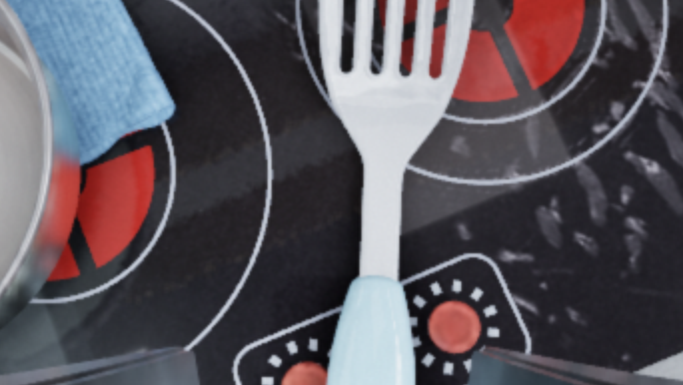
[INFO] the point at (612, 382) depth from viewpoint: 5.2 cm
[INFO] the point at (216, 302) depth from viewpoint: 17.8 cm
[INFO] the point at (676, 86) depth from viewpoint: 18.3 cm
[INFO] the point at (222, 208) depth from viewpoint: 18.1 cm
